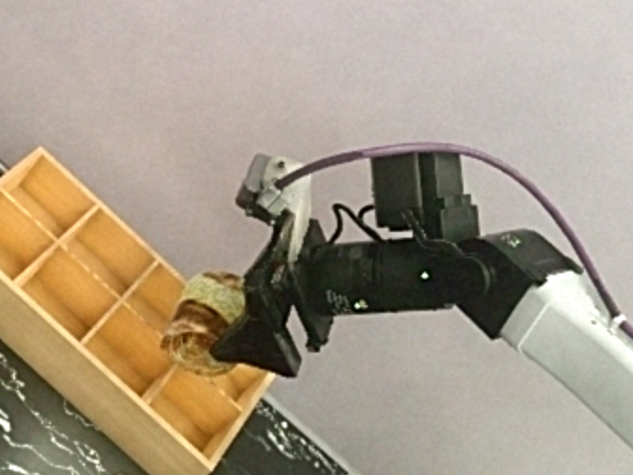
Between the light wooden compartment box at pixel x=68, y=323 and pixel x=357, y=53, how far is it (centimeters)?
Answer: About 35.4 centimeters apart.
Which object, pixel x=541, y=2 or pixel x=618, y=376, has more distance to the camera?
Answer: Pixel x=541, y=2 is further away.
What's the depth to pixel x=569, y=132 (centimeters)?
Answer: Its depth is about 109.3 centimeters.
